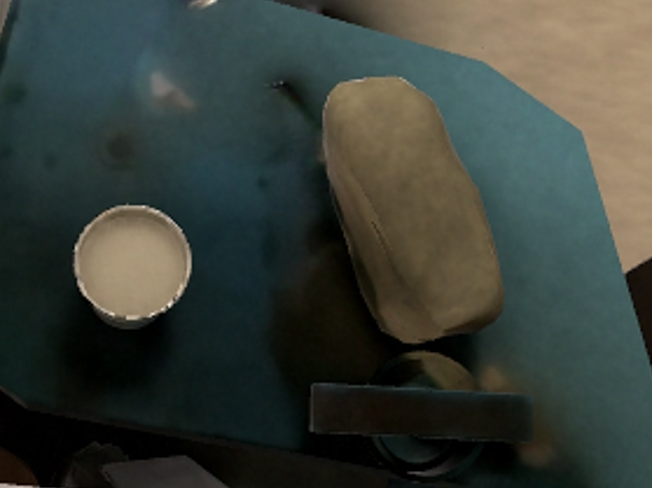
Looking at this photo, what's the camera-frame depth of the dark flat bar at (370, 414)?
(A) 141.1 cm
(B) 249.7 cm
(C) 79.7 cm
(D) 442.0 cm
(C)
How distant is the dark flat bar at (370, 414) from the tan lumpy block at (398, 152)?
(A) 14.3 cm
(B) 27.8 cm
(A)
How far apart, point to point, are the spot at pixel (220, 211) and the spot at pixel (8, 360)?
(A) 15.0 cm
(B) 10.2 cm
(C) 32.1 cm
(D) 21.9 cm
(A)
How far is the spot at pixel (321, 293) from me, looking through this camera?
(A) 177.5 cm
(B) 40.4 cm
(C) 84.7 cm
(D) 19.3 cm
(C)
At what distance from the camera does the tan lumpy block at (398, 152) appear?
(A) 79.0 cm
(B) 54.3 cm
(A)
